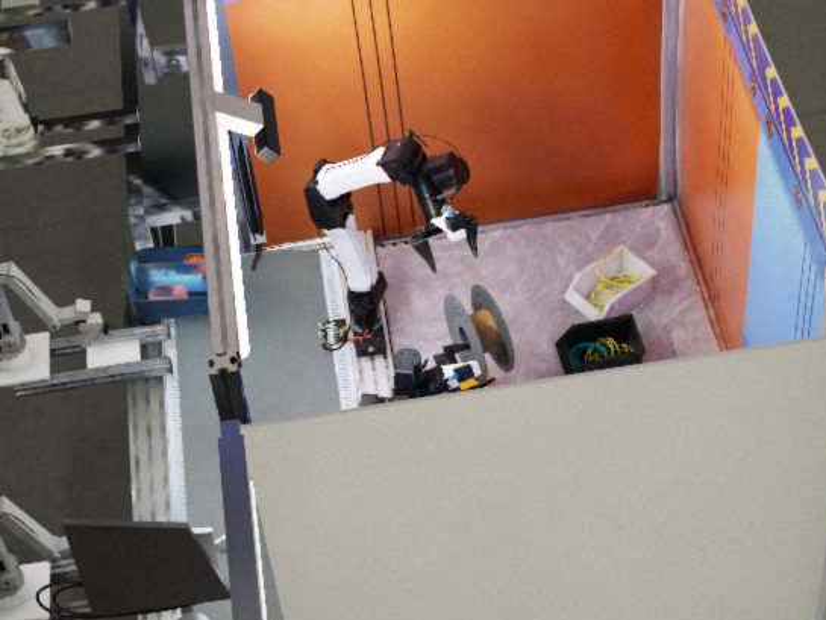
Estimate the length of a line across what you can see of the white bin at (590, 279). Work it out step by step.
True size ≈ 19.1 cm
Edges: (576, 309), (645, 263)
Size in pixels = sqrt((645 - 576)^2 + (309 - 263)^2) = 83 px
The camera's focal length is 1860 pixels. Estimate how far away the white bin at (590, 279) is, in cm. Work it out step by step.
Depth = focal length * true size / size in pixels = 1860 * 19.1 / 83 = 428.0 cm
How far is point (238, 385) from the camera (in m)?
2.914
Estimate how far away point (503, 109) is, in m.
4.252
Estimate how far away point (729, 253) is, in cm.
401.8
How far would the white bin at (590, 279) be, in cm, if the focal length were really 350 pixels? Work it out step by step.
Depth = focal length * true size / size in pixels = 350 * 19.1 / 83 = 80.5 cm
